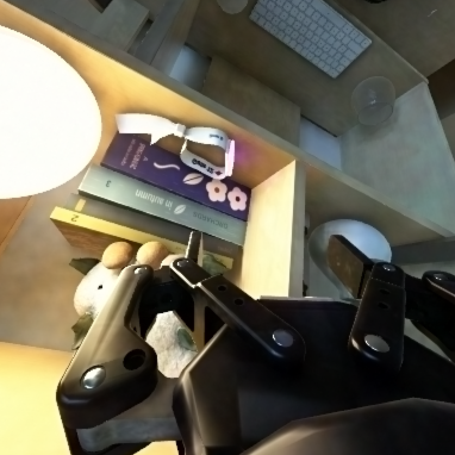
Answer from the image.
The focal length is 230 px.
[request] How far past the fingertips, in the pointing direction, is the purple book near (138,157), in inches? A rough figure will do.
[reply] 5 in.
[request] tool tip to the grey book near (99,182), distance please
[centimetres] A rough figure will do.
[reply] 19 cm.
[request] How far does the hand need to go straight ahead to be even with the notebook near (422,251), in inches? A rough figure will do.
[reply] 9 in.
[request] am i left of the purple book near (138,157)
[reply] No.
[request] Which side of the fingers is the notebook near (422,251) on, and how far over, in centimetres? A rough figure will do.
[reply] 32 cm to the right.
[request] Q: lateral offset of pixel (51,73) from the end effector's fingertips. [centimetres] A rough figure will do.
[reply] 17 cm to the left.
